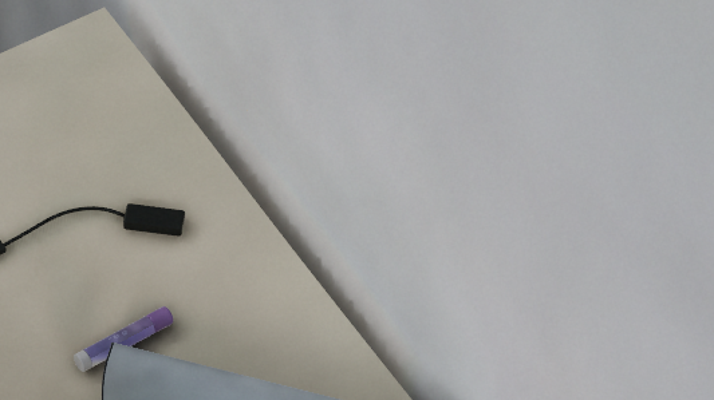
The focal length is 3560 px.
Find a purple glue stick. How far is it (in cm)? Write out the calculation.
Location: (99, 348)
Endpoints: (76, 364), (152, 323)
Apparent size = sqrt((152 - 76)^2 + (364 - 323)^2) = 86 px
True size ≈ 9.4 cm
Depth = focal length * true size / apparent size = 3560 * 9.4 / 86 = 389.1 cm
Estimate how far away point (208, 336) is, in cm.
385.9
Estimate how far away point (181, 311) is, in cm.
387.9
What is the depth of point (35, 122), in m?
4.035
